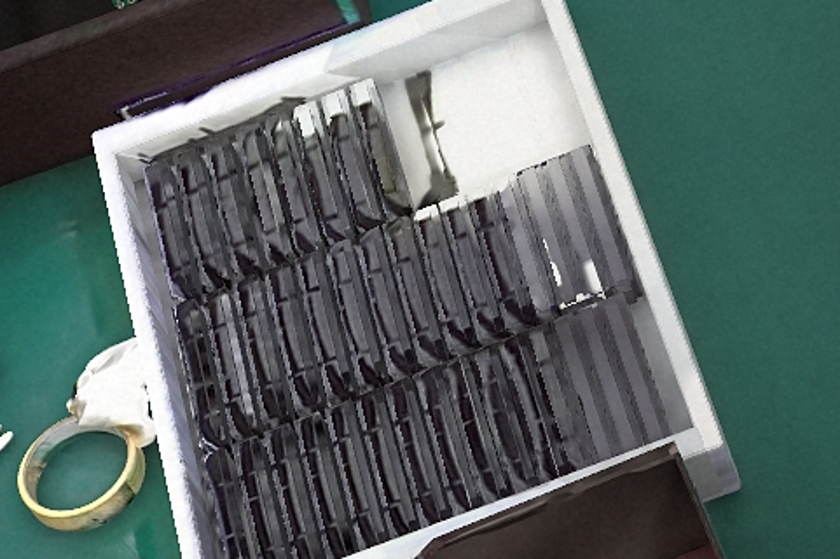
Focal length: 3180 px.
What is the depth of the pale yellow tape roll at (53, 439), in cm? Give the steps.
Actual size ≈ 8.6 cm
Edges: (36, 517), (122, 431)
Size in pixels = sqrt((122 - 36)^2 + (517 - 431)^2) = 122 px
Distance from the camera = focal length * actual size / size in pixels = 3180 * 8.6 / 122 = 224.2 cm
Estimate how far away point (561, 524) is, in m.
1.965
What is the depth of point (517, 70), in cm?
228.7
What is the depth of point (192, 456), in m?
2.160
